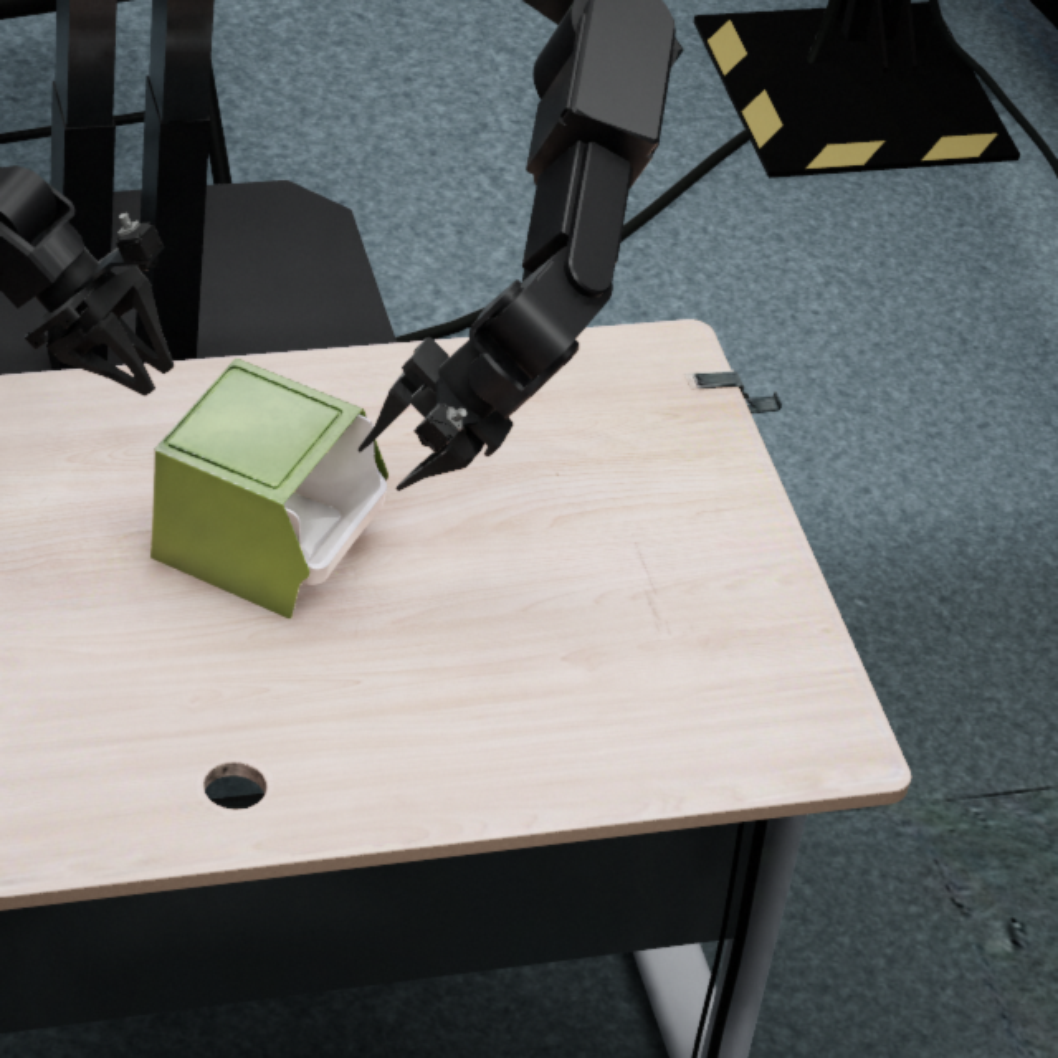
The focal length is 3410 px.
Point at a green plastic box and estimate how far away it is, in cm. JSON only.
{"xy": [237, 462], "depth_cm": 279.5}
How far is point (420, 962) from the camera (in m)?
3.028
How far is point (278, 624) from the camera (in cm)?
284.3
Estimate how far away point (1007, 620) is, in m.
3.842
